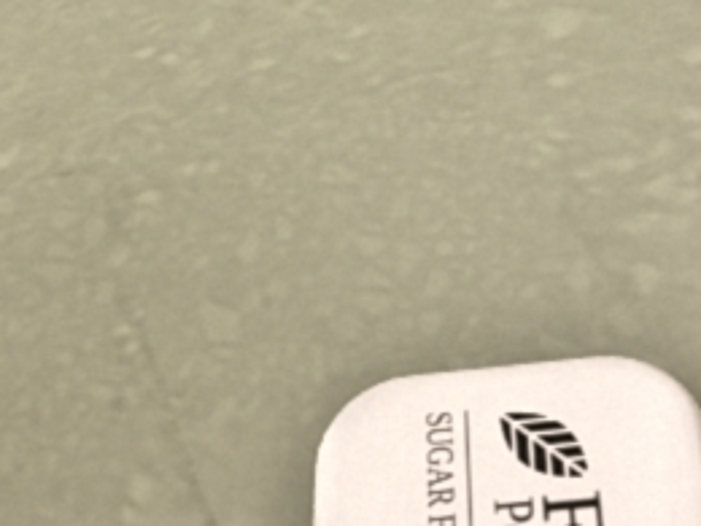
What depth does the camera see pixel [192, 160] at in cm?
Around 25.7 cm.
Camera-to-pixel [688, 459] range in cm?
Around 18.7 cm.
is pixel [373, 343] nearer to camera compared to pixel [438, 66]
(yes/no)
Yes.
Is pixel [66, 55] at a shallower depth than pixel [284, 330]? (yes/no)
No.
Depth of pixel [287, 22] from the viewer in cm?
Around 27.5 cm.
